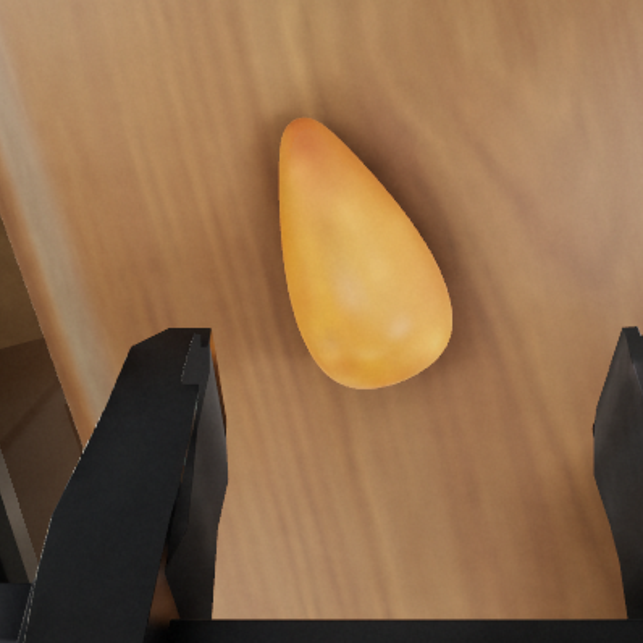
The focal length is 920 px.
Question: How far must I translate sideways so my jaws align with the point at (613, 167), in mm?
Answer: 50 mm right

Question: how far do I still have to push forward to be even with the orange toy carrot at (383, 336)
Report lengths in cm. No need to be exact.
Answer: 4 cm

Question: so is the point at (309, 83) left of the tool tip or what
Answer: Yes

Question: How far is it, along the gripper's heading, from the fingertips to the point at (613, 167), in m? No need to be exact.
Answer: 0.08 m

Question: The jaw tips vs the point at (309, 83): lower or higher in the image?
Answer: Lower

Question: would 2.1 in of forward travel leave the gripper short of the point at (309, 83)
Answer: Yes

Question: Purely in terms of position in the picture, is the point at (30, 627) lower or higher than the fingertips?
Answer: Lower

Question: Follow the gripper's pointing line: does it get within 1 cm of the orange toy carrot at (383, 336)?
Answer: No

